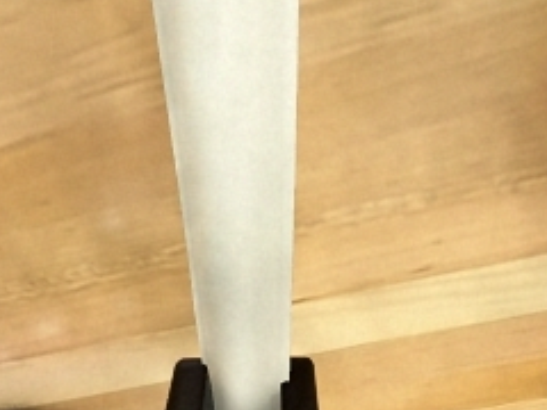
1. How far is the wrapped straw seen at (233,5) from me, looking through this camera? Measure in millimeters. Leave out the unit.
45
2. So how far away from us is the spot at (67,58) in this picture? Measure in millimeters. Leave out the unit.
105
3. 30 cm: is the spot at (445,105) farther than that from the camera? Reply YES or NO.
NO.
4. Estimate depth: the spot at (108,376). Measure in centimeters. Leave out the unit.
18.1
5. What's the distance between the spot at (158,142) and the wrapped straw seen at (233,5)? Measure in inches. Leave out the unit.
3.1
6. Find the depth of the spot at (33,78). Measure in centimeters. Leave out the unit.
10.8
